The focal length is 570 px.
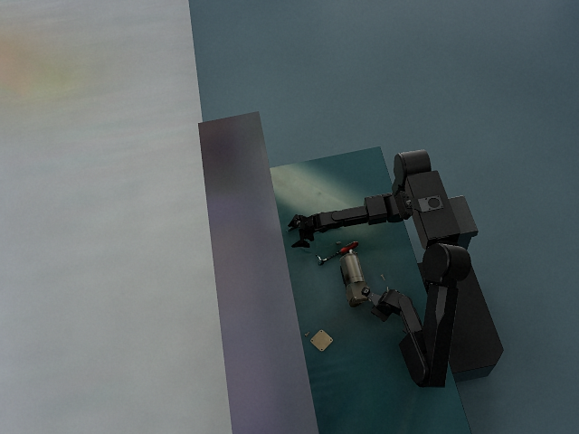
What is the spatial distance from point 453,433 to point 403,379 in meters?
0.262

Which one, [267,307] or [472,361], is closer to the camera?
[267,307]

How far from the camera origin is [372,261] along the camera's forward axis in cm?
250.3

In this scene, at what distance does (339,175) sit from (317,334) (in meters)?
0.799

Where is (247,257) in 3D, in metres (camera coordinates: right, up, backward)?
(-0.155, -0.148, -2.105)

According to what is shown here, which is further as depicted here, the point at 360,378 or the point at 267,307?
the point at 360,378

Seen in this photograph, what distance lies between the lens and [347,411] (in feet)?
7.194

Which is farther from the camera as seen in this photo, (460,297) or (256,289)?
(460,297)

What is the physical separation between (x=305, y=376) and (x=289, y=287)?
1.046ft

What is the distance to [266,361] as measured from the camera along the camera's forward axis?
190.1 cm

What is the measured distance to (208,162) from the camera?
7.695ft

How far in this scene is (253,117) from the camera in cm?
244.1

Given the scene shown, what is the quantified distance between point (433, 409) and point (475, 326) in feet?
2.690

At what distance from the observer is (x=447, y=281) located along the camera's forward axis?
185.1 cm

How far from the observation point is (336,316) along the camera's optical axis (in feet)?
7.846

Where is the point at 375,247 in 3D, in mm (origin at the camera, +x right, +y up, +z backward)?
(383, -134, -2537)

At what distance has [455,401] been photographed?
85.48 inches
